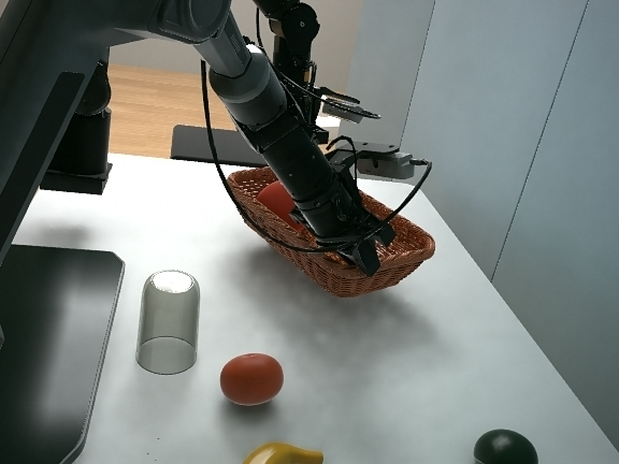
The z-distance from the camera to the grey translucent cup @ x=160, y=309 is 0.63 m.
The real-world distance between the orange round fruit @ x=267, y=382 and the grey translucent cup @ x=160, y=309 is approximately 0.13 m.
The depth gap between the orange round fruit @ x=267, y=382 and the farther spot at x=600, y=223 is 0.31 m.
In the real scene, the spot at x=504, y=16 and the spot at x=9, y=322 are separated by 0.95 m, point to point.
